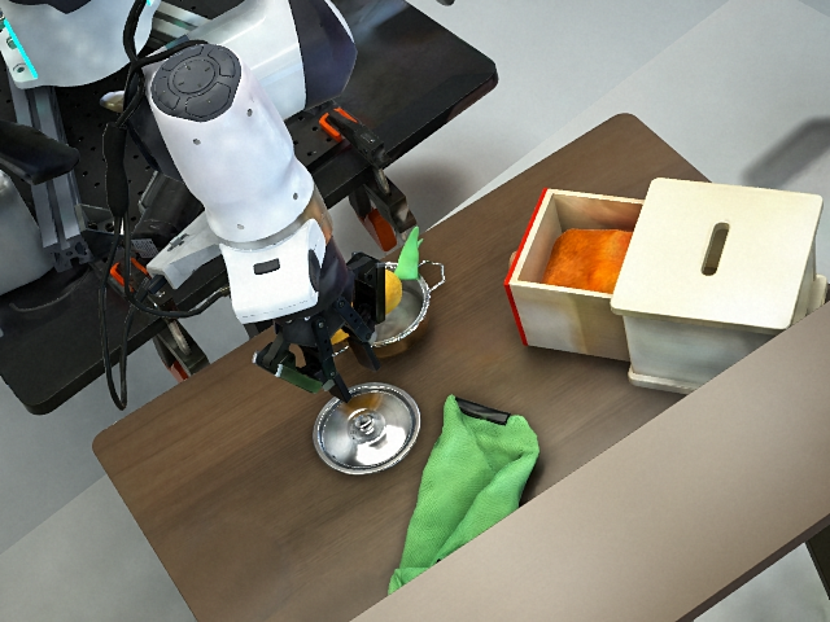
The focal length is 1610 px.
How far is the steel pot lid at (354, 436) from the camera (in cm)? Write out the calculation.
Actual size ≈ 10.0 cm
Endpoints: (319, 457), (414, 401)
Apparent size = √((414 − 319)² + (457 − 401)²) = 110 px
Depth = focal length × actual size ÷ apparent size = 1610 × 10.0 ÷ 110 = 146.4 cm
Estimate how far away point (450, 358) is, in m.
1.48
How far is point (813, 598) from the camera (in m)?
2.02
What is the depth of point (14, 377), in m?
1.57
